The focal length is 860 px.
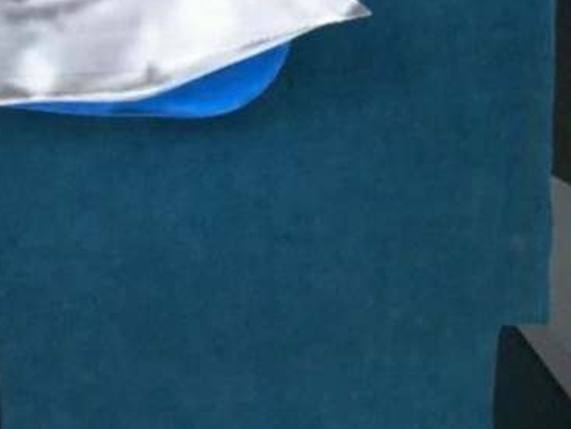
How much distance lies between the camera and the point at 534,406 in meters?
0.13

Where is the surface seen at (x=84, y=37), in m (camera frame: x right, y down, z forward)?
(-0.065, -0.057, 0.279)

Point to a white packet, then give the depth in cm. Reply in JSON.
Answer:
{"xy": [58, 48], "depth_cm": 28.0}

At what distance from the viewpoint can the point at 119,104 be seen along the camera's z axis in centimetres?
34.1

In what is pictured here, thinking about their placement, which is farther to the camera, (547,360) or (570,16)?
(570,16)

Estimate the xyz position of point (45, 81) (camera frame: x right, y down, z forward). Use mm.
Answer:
(-80, -44, 285)

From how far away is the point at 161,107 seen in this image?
0.34 meters

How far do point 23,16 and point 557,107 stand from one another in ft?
1.55

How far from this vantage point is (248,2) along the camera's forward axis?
0.956ft

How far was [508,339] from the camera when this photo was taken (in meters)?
0.14

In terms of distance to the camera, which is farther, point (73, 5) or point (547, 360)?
point (73, 5)

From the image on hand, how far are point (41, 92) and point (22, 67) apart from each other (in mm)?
11

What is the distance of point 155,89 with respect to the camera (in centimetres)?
29.2

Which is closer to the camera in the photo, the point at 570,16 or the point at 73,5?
the point at 73,5

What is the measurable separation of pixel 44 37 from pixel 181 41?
1.75 inches

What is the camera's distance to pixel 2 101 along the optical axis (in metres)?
0.29

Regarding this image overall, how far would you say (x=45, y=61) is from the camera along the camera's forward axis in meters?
0.28
